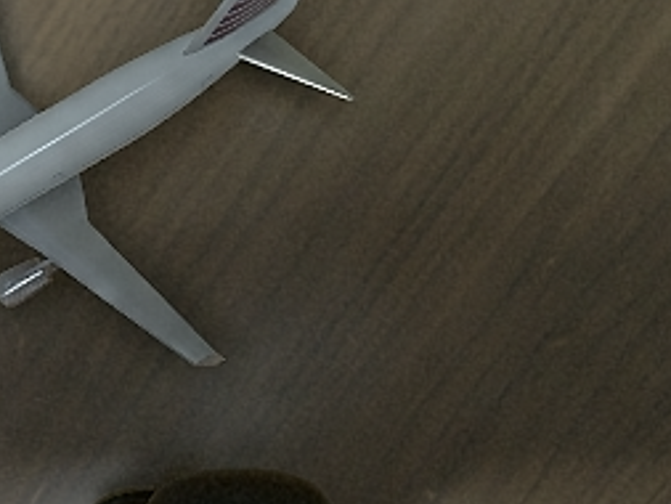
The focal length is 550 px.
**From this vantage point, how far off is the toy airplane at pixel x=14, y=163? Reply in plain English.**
Looking through the camera, the toy airplane at pixel x=14, y=163 is about 11.3 centimetres away.

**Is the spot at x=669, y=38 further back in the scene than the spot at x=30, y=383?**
Yep.

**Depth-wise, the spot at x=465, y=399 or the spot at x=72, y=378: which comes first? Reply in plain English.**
Weighing the spot at x=465, y=399 against the spot at x=72, y=378 for camera distance, the nearer is the spot at x=72, y=378.

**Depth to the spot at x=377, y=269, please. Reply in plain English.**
Relative to the camera, the spot at x=377, y=269 sits at a depth of 15.5 centimetres.

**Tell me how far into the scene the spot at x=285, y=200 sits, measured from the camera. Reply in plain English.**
The distance from the camera to the spot at x=285, y=200 comes out to 15.1 centimetres.

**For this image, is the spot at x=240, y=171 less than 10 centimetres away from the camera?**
Nope.

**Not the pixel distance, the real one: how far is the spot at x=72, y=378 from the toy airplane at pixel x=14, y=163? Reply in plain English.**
Straight-line distance, the spot at x=72, y=378 to the toy airplane at pixel x=14, y=163: 5.7 centimetres.

